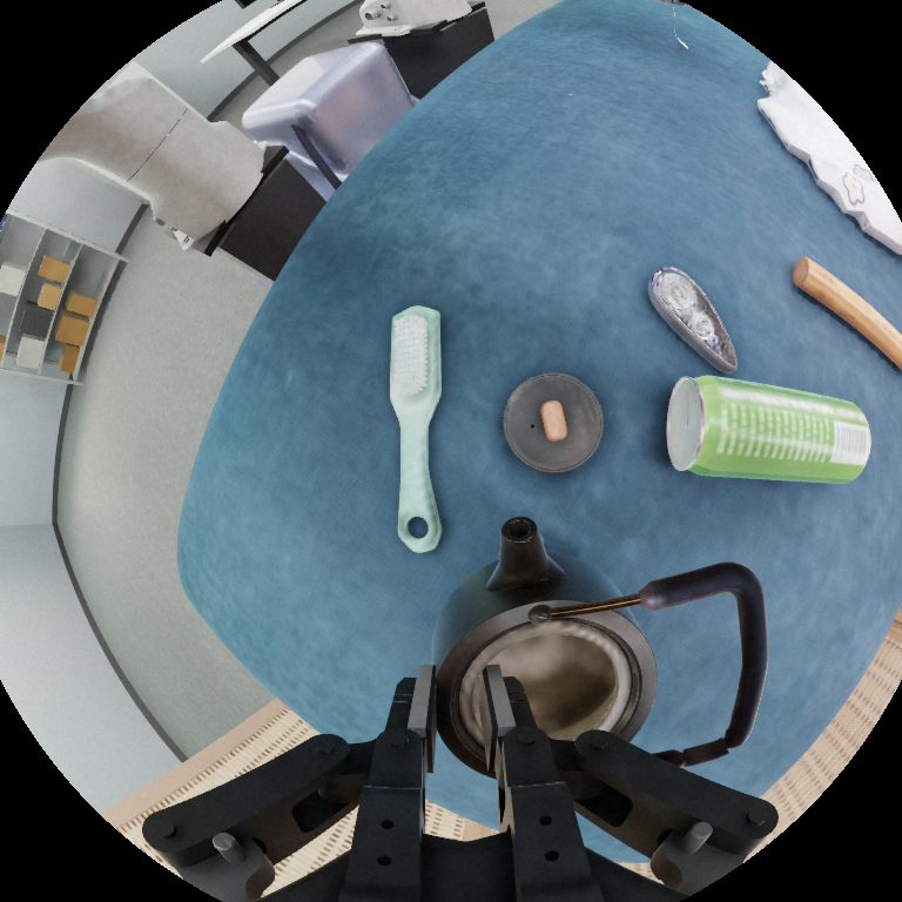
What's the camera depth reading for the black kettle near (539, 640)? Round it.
14 cm
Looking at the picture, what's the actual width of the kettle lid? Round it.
6 cm
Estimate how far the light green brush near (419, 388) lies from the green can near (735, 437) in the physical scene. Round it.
18 cm
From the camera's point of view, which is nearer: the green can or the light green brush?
the green can
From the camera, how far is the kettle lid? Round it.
18 cm
